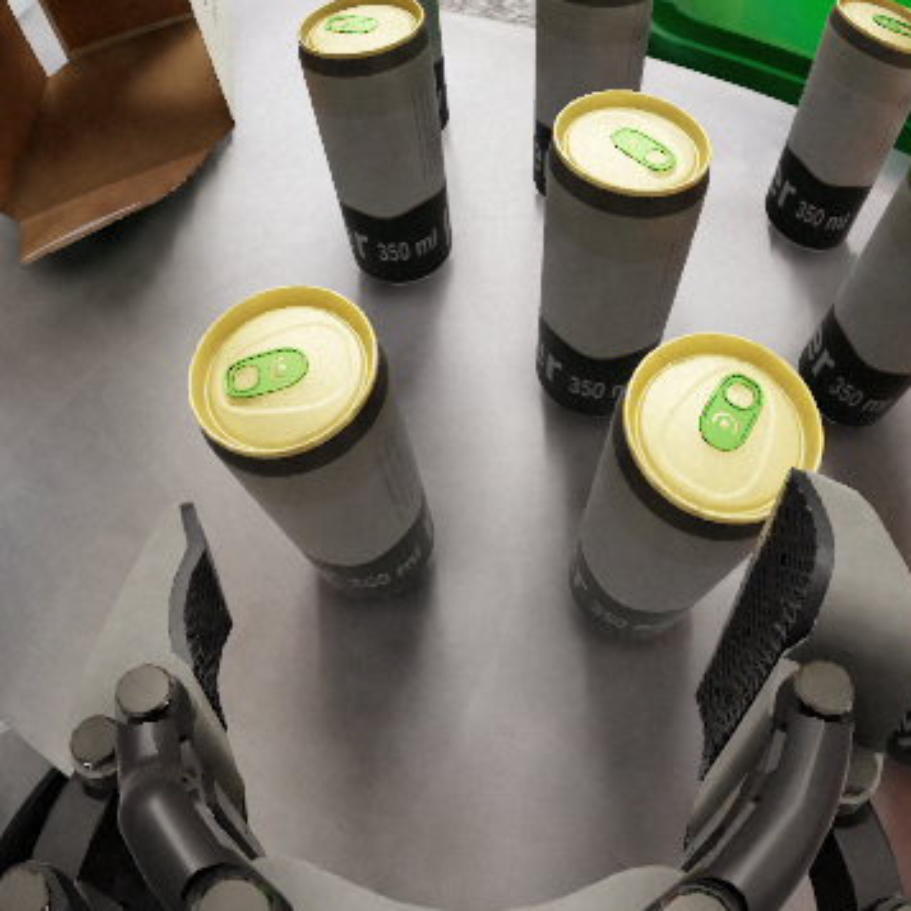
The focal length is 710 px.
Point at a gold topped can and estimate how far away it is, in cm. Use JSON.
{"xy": [299, 452], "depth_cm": 17.8}
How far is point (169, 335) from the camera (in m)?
0.385
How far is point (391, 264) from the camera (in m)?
0.362
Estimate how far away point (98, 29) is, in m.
0.518
